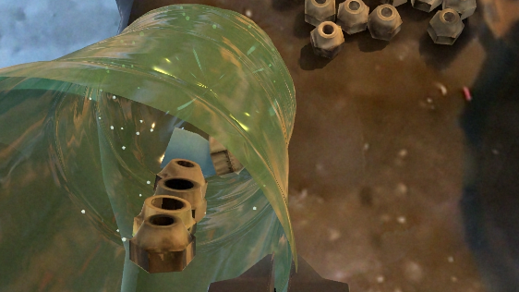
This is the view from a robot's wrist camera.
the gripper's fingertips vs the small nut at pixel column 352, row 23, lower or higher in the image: Lower
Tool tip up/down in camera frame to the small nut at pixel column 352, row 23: Up
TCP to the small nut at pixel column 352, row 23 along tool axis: 25.6 cm
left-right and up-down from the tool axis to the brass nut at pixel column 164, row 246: Left: 5.0 cm; down: 2.7 cm
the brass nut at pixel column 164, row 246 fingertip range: 9.3 cm
